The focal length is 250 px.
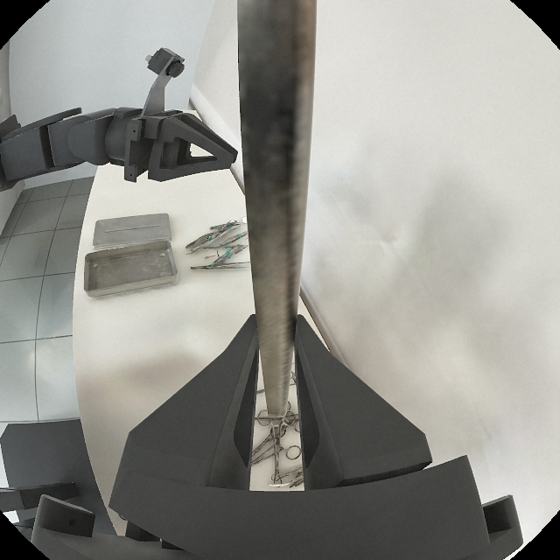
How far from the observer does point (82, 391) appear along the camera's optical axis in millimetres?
295

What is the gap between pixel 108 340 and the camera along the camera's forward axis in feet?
1.205

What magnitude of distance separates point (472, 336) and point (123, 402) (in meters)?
0.537

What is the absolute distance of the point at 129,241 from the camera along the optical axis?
503 mm

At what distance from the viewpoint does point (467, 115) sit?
0.213 m

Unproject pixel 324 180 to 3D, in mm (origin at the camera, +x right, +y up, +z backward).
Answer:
(93, 209, -492)

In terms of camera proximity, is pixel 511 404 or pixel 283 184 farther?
pixel 511 404

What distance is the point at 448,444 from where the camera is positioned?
29.2cm

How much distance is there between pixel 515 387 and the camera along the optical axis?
204 millimetres

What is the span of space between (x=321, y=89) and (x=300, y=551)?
625 mm

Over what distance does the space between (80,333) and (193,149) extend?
842 millimetres

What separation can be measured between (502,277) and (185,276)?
560mm

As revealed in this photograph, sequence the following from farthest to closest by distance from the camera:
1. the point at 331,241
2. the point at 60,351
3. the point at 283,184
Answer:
the point at 60,351, the point at 331,241, the point at 283,184

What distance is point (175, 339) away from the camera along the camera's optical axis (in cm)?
42.0

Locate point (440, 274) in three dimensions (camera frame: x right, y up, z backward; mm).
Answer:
(231, 8, -308)

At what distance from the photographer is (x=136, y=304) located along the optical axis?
0.432 meters

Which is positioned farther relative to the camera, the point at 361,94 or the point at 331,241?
the point at 331,241
